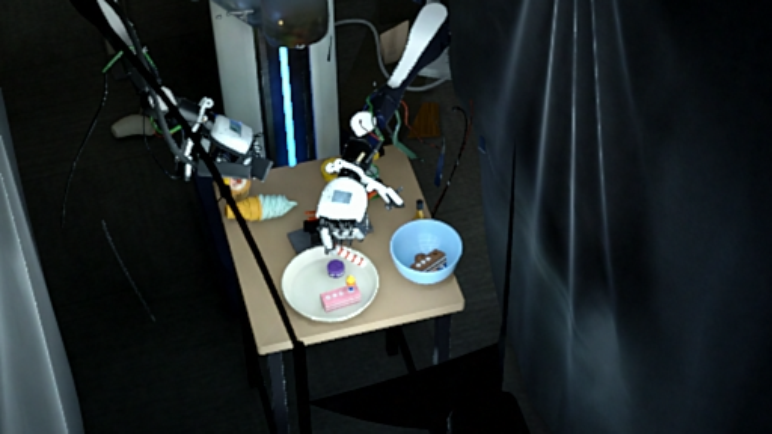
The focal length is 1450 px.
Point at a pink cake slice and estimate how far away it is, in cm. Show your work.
Location: (327, 302)
Endpoints: (321, 304), (360, 291)
Apparent size = sqrt((360 - 321)^2 + (304 - 291)^2) = 41 px
Physical size ≈ 8.3 cm
Depth = focal length * physical size / apparent size = 1450 * 8.3 / 41 = 293.5 cm
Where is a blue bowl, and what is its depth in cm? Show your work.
Location: (403, 255)
Endpoints: (390, 251), (461, 251)
Apparent size = 461 - 390 = 71 px
Physical size ≈ 14.6 cm
Depth = focal length * physical size / apparent size = 1450 * 14.6 / 71 = 298.2 cm
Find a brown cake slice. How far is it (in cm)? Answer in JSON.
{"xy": [428, 258], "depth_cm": 300.7}
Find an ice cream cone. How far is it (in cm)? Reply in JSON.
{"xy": [270, 208], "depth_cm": 311.4}
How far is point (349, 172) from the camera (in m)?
2.877
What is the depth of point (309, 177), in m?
3.227
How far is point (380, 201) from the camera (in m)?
3.176
